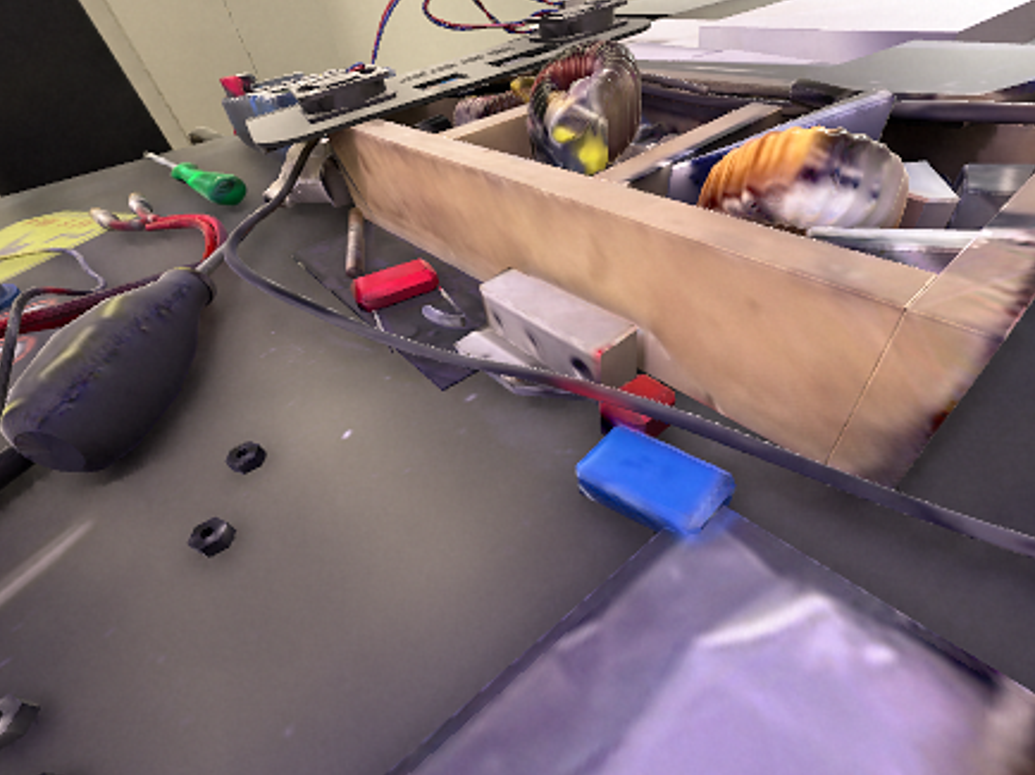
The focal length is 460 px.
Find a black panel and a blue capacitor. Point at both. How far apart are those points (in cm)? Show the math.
Black panel: pixel (373, 96), depth ≈ 20.6 cm
Blue capacitor: pixel (640, 473), depth ≈ 10.0 cm
Offset in the image plane ≈ 18.3 cm
Depth offset = 20.6 - 10.0 = 10.6 cm
Total distance = √(offset in the image plane² + depth offset²) = √(18.3² + 10.6²) = 21.1 cm
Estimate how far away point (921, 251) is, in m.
0.087
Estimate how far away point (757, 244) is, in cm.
9.4
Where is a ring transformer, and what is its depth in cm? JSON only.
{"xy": [573, 122], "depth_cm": 14.5}
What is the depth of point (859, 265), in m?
0.085
